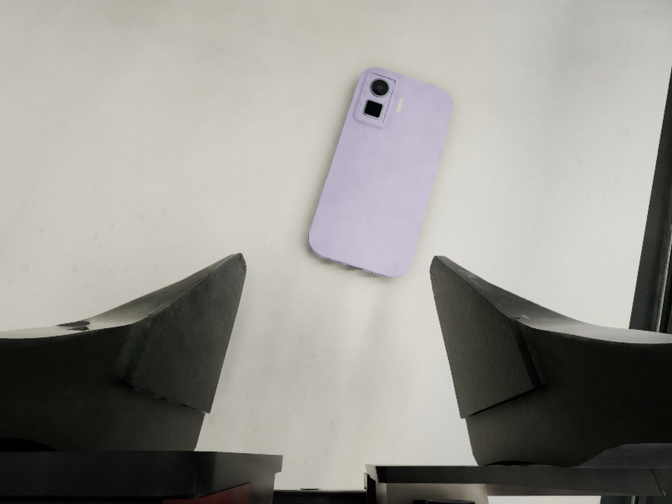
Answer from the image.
| the light purple phone at pixel (391, 121) grasp width (mm) | 75 |
| depth reading for the light purple phone at pixel (391, 121) (mm) | 236 |
| the light purple phone at pixel (391, 121) length (mm) | 152 |
